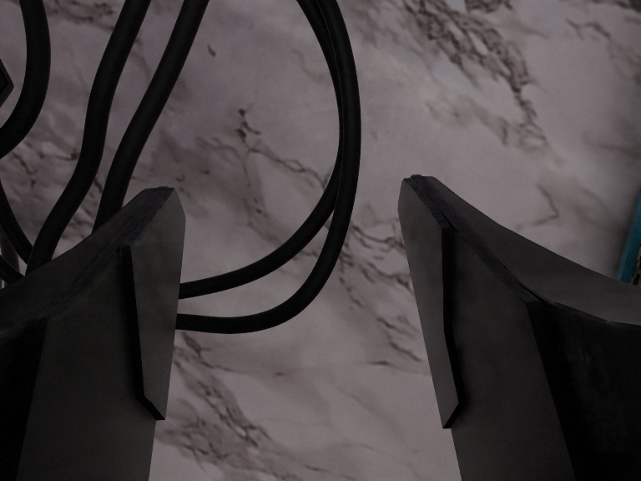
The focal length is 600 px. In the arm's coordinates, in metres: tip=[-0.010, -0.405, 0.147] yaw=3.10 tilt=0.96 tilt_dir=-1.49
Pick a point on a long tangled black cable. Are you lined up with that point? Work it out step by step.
Long tangled black cable: pixel (82, 183)
Going straight down, the gripper lands at: (348, 165)
Gap right in the picture ≈ -0.069 m
Gap up in the picture ≈ 0.000 m
Picture right, in the arm's axes = (cos(yaw), sin(yaw)) = (cos(3.10), sin(3.10)) = (-0.999, 0.042)
Picture up, in the arm's axes = (-sin(yaw), cos(yaw)) = (-0.042, -0.999)
Move = gap right · picture right + gap up · picture up = -0.069 · (-0.999, 0.042) + 0.000 · (-0.042, -0.999) = (0.069, -0.003) m
New position = tip + move = (-0.010, -0.405) + (0.069, -0.003) = (0.059, -0.408) m
Length of the move = √(0.069² + (-0.003)²) = 0.069 m
Lined up (within 0.02 m)? 0.069 ≥ 0.02, so no
